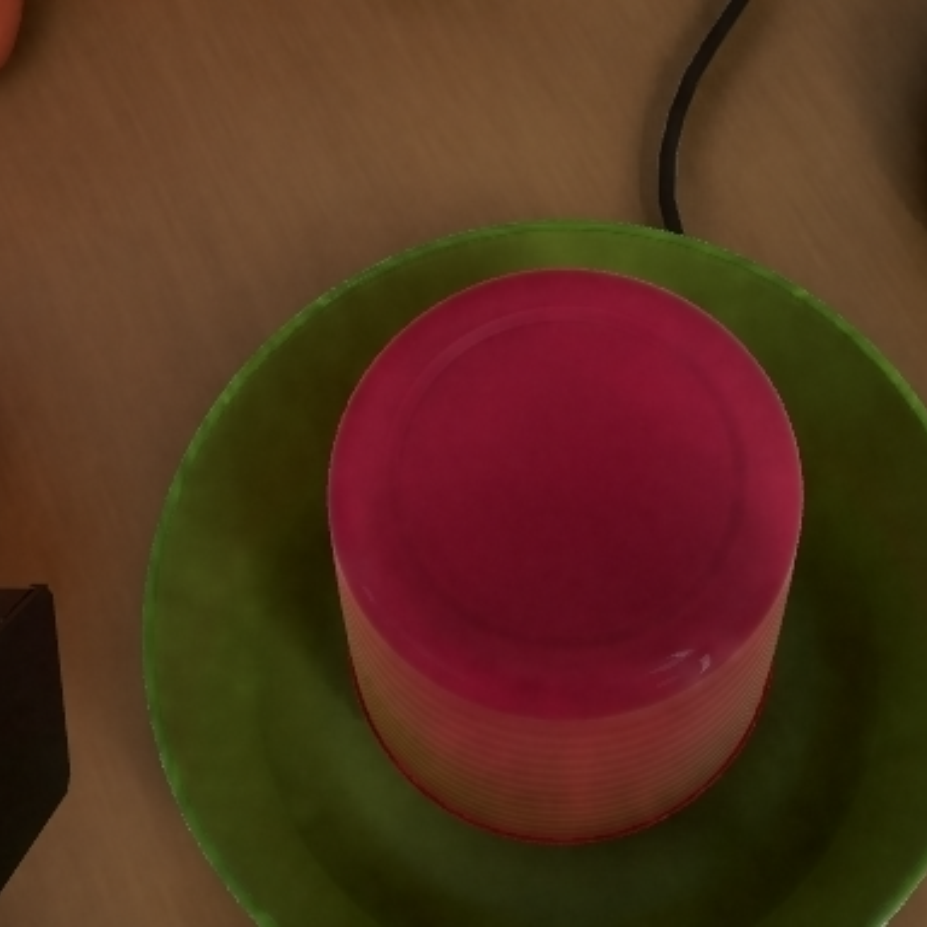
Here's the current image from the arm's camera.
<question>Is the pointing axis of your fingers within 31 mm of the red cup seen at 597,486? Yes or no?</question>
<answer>Yes.</answer>
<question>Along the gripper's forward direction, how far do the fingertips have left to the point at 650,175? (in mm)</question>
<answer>140 mm.</answer>
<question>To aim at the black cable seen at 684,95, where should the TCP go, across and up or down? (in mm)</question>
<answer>Right: 30 mm and up: 52 mm.</answer>
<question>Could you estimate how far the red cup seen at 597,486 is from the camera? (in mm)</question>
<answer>167 mm.</answer>
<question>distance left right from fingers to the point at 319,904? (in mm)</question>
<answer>Left: 29 mm.</answer>
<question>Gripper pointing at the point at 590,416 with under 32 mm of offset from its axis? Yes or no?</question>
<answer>Yes.</answer>
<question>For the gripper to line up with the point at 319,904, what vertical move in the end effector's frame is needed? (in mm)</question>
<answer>Down: 60 mm.</answer>
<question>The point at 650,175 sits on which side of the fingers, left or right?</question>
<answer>Right.</answer>
